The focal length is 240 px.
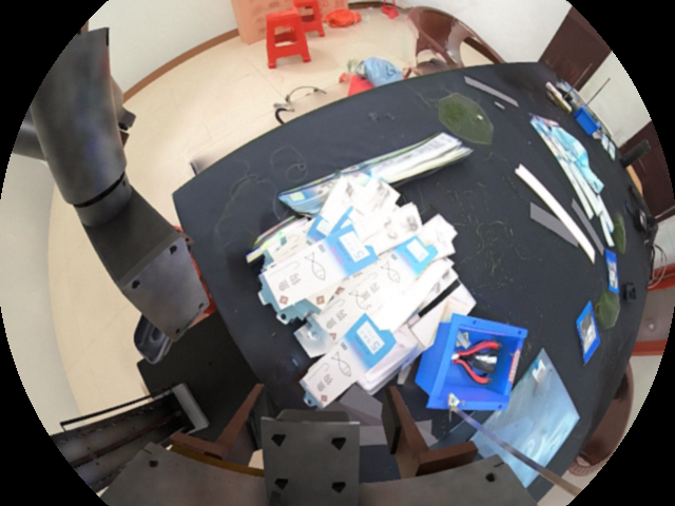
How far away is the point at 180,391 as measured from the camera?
1.873 ft

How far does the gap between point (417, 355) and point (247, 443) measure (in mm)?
289

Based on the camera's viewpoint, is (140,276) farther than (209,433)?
No

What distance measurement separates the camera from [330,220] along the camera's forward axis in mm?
338

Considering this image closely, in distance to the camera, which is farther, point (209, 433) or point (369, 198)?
point (209, 433)

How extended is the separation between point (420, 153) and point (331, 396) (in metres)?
0.426

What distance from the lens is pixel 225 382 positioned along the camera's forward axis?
60.5 centimetres

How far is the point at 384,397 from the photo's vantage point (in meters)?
0.123

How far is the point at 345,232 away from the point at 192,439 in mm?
245

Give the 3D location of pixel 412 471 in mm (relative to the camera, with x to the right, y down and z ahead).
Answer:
(32, 92, 65)

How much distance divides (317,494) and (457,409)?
0.842ft

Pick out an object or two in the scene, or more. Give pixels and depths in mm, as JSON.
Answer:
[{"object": "blue plastic box", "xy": [467, 395], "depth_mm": 255}, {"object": "white strip", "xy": [555, 209], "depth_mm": 396}, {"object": "brown armchair", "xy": [432, 57], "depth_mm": 965}]

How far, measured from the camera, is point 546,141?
1.504 feet

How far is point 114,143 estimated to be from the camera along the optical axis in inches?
2.89

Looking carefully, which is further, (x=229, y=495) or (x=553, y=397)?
(x=553, y=397)

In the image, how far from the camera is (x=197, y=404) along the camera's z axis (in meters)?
0.577

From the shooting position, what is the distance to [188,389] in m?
0.586

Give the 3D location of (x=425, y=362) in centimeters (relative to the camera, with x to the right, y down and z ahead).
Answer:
(12.9, 16.0, 30.3)
